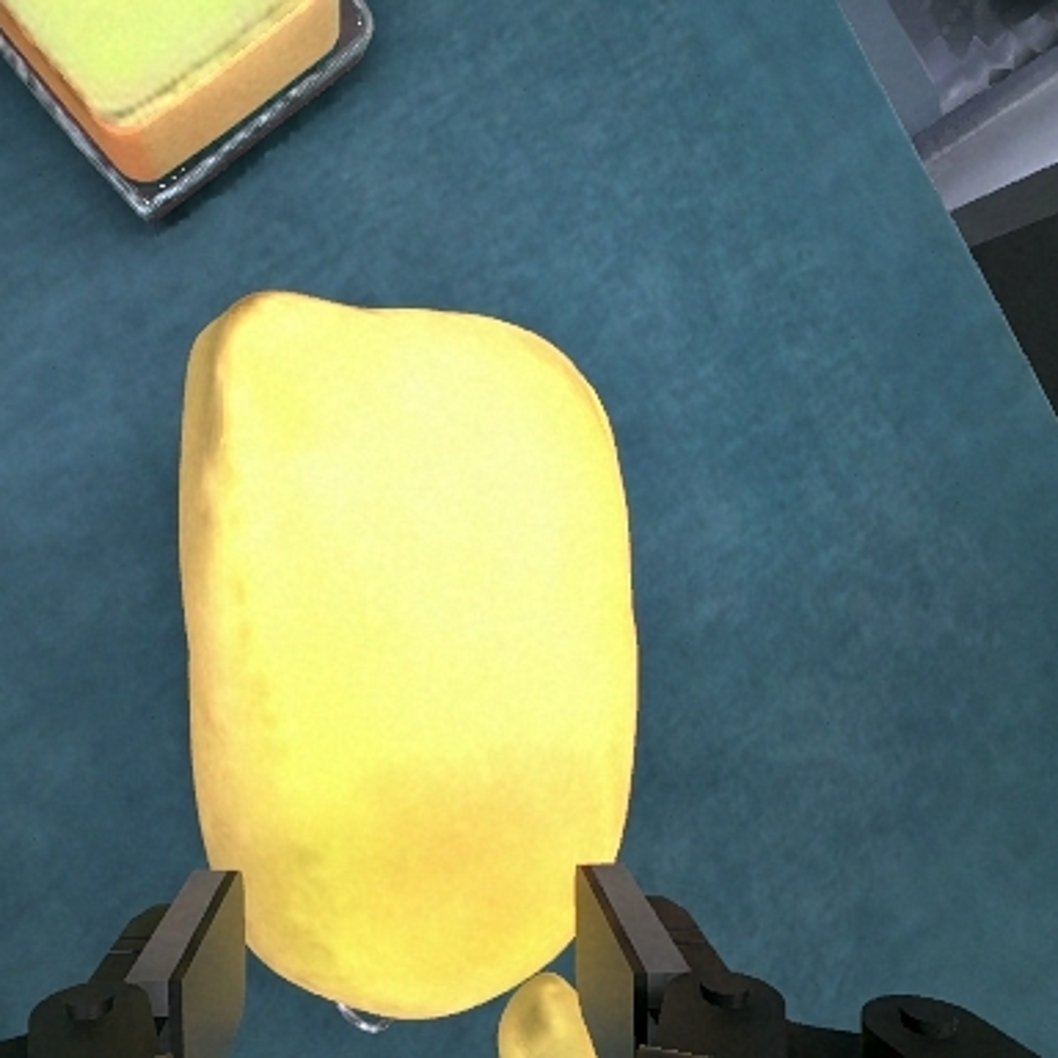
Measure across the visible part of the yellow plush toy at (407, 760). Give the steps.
Physical size ≈ 14.6 cm
Endpoints: (407, 308), (407, 1018)
Apparent size = 1018 − 308 = 710 px
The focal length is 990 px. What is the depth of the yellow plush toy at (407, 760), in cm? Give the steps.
Distance = focal length × physical size / apparent size = 990 × 14.6 / 710 = 20.4 cm
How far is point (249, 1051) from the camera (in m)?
0.281
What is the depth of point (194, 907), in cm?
13.1
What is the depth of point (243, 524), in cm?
18.6
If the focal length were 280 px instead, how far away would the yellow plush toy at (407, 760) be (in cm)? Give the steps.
Distance = focal length × physical size / apparent size = 280 × 14.6 / 710 = 5.8 cm
